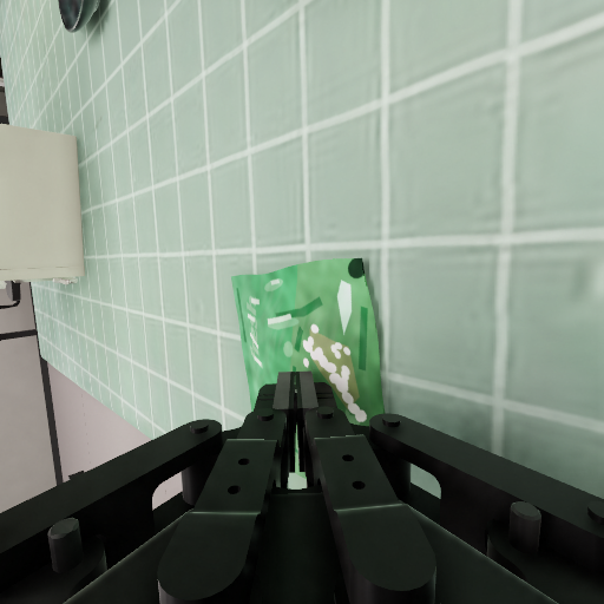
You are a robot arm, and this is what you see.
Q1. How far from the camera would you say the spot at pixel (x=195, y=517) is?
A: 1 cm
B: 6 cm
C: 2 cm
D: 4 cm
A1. B

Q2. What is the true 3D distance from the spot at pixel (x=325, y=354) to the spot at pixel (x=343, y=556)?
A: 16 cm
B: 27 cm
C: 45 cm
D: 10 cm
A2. D

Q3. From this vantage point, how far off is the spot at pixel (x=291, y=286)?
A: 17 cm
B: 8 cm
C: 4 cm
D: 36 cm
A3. A

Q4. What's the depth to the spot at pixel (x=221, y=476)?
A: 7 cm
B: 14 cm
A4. A

